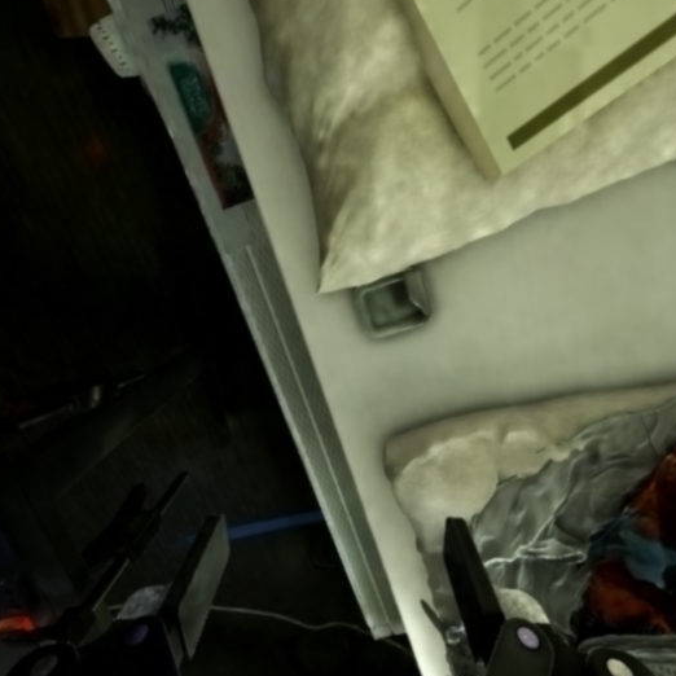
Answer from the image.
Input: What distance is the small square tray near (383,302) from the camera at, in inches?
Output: 9.9 in
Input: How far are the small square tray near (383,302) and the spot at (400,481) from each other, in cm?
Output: 13.3 cm
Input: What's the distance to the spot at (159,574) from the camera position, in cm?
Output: 132.0 cm
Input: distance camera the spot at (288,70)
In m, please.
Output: 0.169 m
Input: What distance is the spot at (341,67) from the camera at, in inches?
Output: 6.0 in
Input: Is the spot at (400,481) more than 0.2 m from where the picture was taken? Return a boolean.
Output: True
